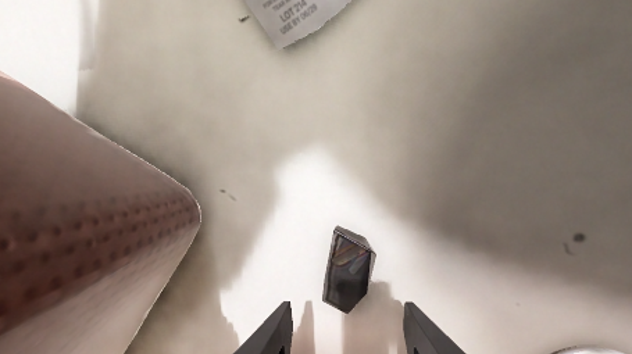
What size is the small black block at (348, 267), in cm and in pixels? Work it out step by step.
Real size ≈ 4.0 cm
Edges: (338, 309), (357, 234)
Size in the image = √((357 - 338)² + (309 - 234)²) = 77 px
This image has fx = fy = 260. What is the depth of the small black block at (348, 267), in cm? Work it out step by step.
Distance from the camera = focal length · real size / size in the image = 260 · 4.0 / 77 = 13.5 cm
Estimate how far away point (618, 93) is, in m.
0.109
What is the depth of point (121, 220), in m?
0.093
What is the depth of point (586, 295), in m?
0.122
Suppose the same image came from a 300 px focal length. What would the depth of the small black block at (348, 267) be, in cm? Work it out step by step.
Distance from the camera = focal length · real size / size in the image = 300 · 4.0 / 77 = 15.6 cm
